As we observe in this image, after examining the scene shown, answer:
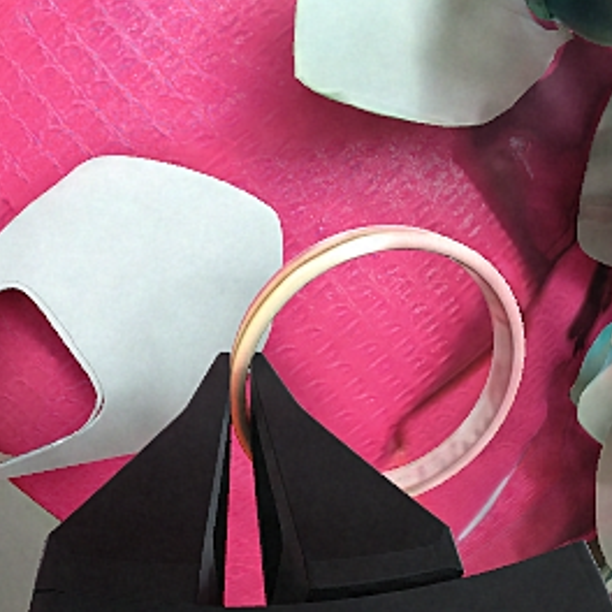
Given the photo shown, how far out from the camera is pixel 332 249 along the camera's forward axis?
0.338 feet

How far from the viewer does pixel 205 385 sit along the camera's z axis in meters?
0.091

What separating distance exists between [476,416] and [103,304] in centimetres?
14.0

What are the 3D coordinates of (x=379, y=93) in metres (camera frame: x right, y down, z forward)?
(0.028, -0.076, 0.147)

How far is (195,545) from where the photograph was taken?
0.148 feet

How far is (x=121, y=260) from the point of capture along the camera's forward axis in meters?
0.157

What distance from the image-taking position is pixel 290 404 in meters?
0.084

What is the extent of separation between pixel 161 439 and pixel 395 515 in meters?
0.039

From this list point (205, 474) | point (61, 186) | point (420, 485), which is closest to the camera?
point (205, 474)

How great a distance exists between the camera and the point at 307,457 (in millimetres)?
66

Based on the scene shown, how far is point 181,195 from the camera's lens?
0.510 feet

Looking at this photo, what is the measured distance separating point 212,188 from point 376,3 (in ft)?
0.293

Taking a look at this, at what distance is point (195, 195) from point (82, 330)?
0.228ft

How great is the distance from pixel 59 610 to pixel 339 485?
40 mm

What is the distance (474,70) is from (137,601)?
19.1 centimetres

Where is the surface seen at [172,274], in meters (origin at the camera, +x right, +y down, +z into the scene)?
(-0.050, -0.011, 0.161)

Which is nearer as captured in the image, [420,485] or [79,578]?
[79,578]

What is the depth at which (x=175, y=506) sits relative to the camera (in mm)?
52

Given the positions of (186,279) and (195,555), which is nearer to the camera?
(195,555)

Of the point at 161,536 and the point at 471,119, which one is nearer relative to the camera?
the point at 161,536

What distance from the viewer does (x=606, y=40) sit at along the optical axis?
0.408ft

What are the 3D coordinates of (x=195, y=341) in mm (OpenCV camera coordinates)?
(-43, 15, 172)

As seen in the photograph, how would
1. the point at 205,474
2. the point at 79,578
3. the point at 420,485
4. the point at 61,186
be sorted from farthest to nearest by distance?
the point at 61,186
the point at 420,485
the point at 205,474
the point at 79,578
